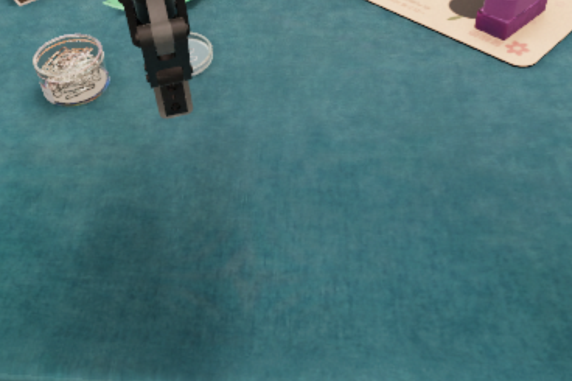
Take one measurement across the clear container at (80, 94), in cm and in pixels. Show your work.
Actual size ≈ 5.8 cm
Edges: (39, 81), (103, 59)
Size in the image = √((103 − 39)² + (81 − 59)²) = 68 px
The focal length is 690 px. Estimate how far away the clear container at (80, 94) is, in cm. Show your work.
Distance from the camera = focal length × actual size / size in the image = 690 × 5.8 / 68 = 58.9 cm
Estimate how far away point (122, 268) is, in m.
0.459
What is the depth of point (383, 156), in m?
0.508
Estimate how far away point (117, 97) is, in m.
0.592
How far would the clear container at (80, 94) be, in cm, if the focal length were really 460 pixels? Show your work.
Distance from the camera = focal length × actual size / size in the image = 460 × 5.8 / 68 = 39.2 cm
